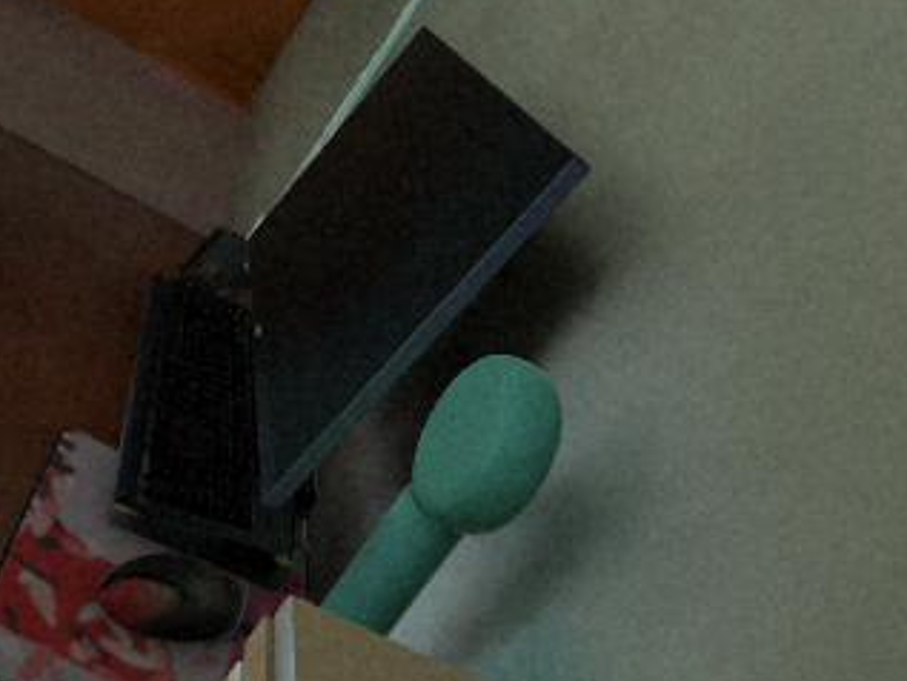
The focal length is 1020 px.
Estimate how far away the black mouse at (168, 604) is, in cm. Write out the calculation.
Actual size ~ 5.6 cm
Edges: (161, 640), (178, 555)
Size in pixels = sqrt((178 - 161)**2 + (640 - 555)**2) = 87 px
Distance from the camera = focal length * actual size / size in pixels = 1020 * 5.6 / 87 = 65.7 cm
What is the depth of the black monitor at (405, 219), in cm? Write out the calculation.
Actual size ~ 31.7 cm
Edges: (257, 404), (507, 94)
Size in pixels = sqrt((507 - 257)**2 + (404 - 94)**2) = 398 px
Distance from the camera = focal length * actual size / size in pixels = 1020 * 31.7 / 398 = 81.2 cm
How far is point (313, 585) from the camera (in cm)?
95.1
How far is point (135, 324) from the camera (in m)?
1.051
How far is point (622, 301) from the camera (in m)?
0.696
